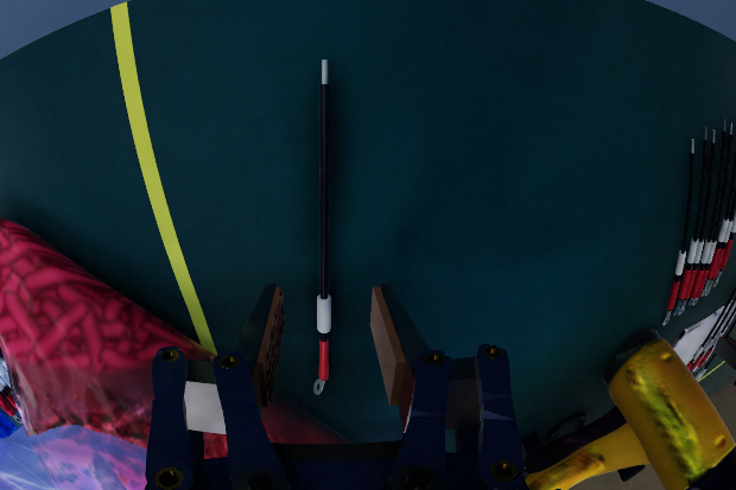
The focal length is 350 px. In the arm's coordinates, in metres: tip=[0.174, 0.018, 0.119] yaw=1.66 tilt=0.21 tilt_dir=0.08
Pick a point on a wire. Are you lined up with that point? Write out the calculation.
Wire: at (324, 148)
Where the gripper would land: (326, 272)
Offset right in the picture ≈ -0.001 m
Offset up in the picture ≈ 0.063 m
Picture right, in the arm's axes = (cos(yaw), sin(yaw)) = (cos(1.66), sin(1.66)) = (-0.089, 0.996)
Picture up, in the arm's axes = (-sin(yaw), cos(yaw)) = (-0.996, -0.089)
Move = offset right × picture right + offset up × picture up = -0.001 × (-0.089, 0.996) + 0.063 × (-0.996, -0.089) = (-0.063, -0.007) m
New position = tip + move = (0.174, 0.018) + (-0.063, -0.007) = (0.111, 0.011) m
Length of the move = √((-0.063)² + (-0.007)²) = 0.063 m
Lined up (within 0.02 m)? 0.063 ≥ 0.02, so no
